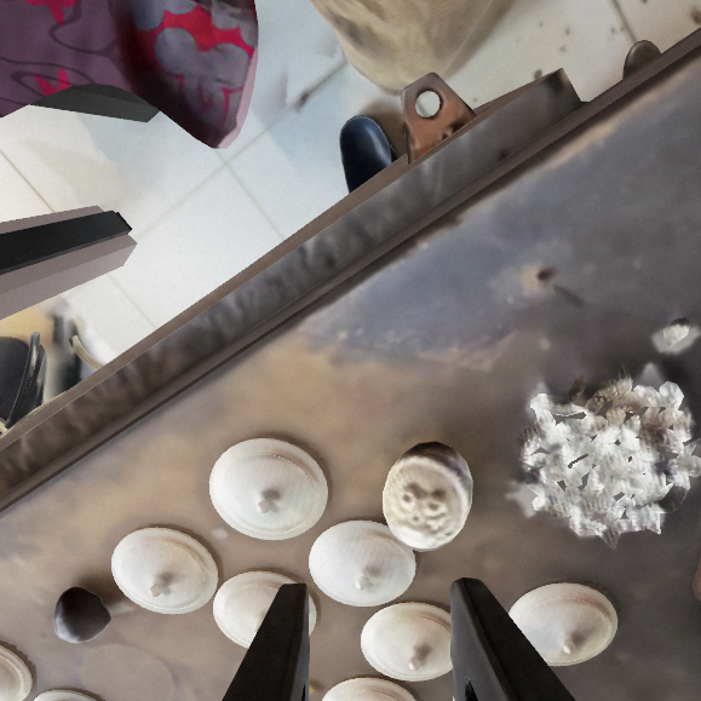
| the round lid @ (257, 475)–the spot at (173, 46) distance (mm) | 385 |
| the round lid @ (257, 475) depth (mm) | 120 |
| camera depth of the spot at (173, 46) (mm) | 383 |
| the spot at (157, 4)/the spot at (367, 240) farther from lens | spot at (157, 4) |
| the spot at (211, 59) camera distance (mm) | 392 |
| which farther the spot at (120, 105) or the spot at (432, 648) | spot at (120, 105) |
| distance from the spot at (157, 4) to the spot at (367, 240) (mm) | 365 |
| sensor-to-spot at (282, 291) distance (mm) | 129 |
